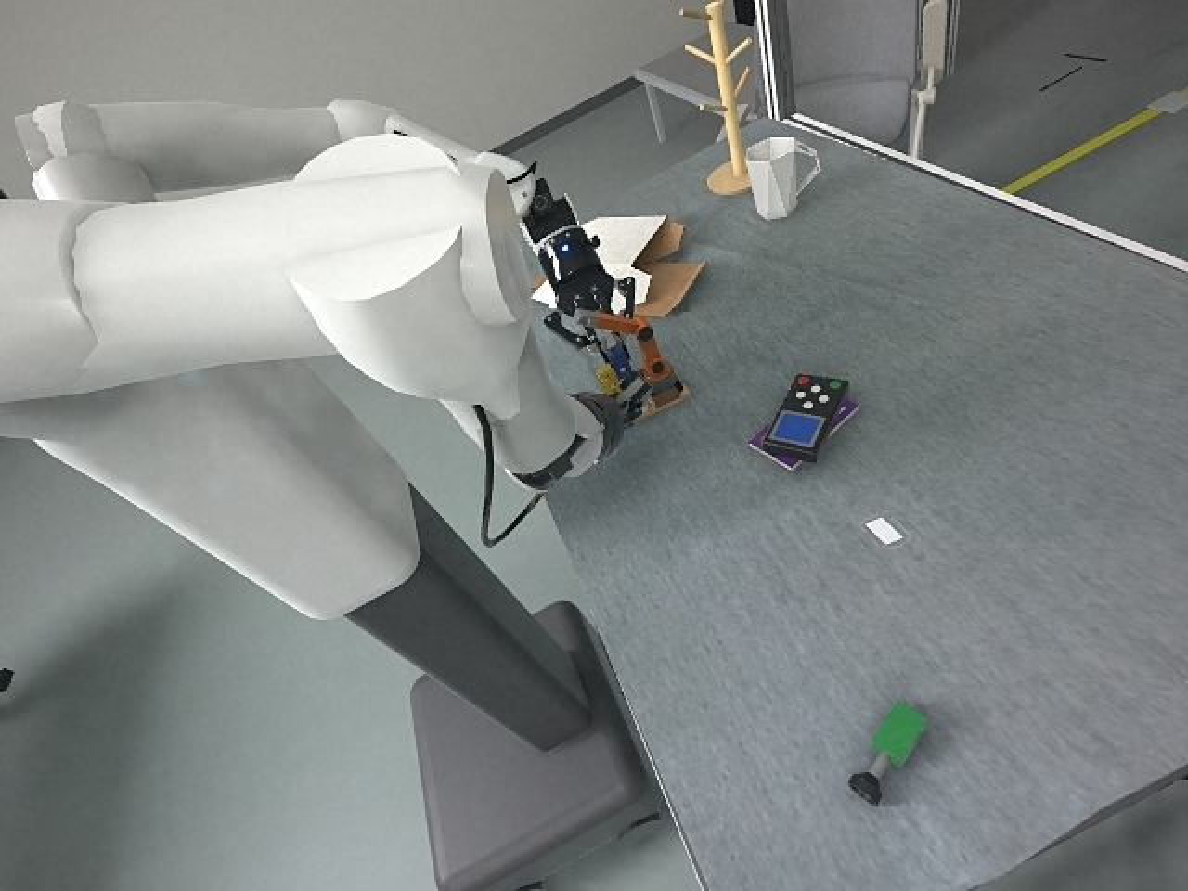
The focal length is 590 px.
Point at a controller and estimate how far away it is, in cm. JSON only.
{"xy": [789, 429], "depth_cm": 65.2}
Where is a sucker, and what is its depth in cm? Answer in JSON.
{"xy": [897, 752], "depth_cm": 43.4}
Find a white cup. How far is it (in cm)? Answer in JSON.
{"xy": [767, 169], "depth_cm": 90.2}
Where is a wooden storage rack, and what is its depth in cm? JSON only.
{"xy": [732, 171], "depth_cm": 110.5}
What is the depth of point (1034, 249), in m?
0.738
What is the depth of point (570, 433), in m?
0.436
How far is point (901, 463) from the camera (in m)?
0.610
